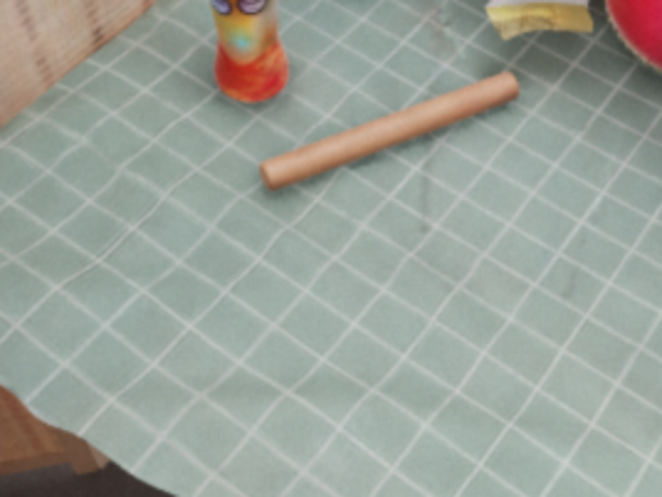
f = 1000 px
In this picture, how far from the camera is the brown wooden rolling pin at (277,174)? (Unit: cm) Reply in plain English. The camera is 82.3 centimetres from the brown wooden rolling pin at (277,174).
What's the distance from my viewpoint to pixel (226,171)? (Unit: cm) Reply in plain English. Close to 85.0 centimetres.
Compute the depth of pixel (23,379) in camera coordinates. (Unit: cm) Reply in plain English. Roughly 74.0 centimetres from the viewpoint.
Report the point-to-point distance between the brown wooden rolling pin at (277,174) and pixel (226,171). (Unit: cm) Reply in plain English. I get 5.2 centimetres.
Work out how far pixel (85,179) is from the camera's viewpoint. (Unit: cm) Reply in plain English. About 84.4 centimetres.
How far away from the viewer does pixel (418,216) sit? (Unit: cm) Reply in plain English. Roughly 82.6 centimetres from the viewpoint.
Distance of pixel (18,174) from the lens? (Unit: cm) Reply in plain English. That's 84.6 centimetres.
